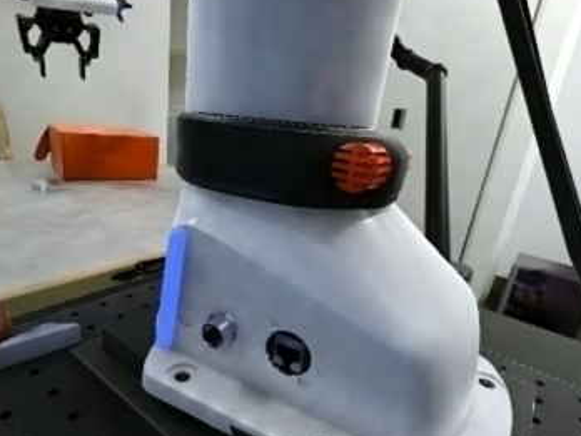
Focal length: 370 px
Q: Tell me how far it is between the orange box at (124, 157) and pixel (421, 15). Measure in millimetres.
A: Just about 1736 mm.
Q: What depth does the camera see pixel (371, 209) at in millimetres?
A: Around 190 mm.
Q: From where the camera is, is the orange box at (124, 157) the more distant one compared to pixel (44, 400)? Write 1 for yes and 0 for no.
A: 1
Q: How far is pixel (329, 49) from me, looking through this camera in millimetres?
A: 171 mm, roughly.
